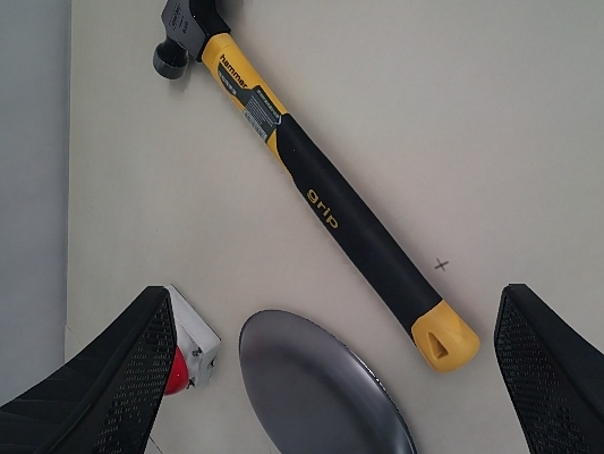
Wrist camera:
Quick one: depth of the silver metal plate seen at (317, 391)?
About 42.6 cm.
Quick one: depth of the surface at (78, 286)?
About 79.9 cm.
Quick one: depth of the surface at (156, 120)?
About 46.6 cm.
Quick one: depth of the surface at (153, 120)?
About 46.9 cm.
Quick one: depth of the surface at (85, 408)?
About 10.8 cm.
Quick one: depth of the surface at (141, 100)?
About 47.0 cm.
